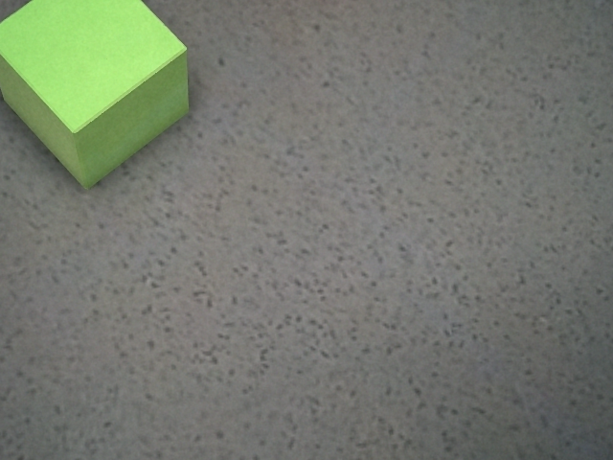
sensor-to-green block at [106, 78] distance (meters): 0.536
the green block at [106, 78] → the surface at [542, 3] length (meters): 0.207
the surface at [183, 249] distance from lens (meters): 0.572
